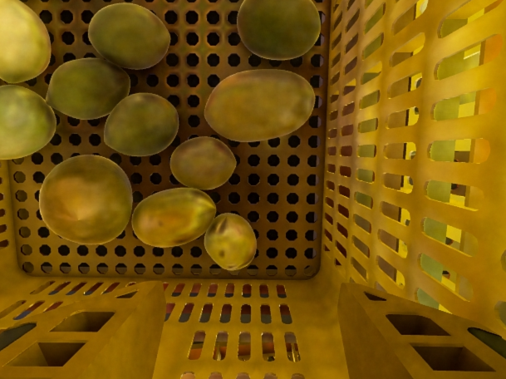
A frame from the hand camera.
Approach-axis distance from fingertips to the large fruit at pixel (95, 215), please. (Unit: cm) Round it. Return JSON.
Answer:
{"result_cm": 11}
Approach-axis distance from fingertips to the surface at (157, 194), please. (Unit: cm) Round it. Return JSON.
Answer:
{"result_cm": 15}
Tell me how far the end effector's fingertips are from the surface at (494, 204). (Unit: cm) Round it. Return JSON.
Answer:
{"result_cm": 8}
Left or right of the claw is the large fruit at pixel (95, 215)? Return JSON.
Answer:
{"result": "left"}
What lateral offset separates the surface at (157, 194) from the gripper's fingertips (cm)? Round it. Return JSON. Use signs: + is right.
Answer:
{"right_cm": -9}
